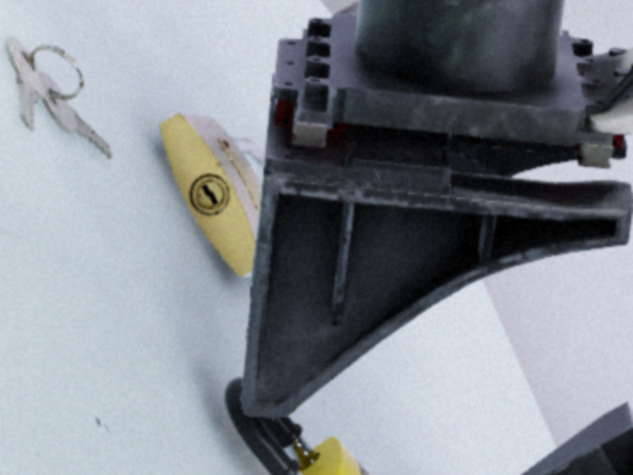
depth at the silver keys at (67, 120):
36 inches.
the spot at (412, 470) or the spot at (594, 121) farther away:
The spot at (412, 470).
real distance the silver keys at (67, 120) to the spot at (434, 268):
5 inches.
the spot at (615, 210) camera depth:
33 inches.
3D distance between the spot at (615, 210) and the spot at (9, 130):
7 inches.
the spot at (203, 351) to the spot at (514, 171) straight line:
4 inches.
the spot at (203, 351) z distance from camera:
37 inches.
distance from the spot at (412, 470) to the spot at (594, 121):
12 inches.
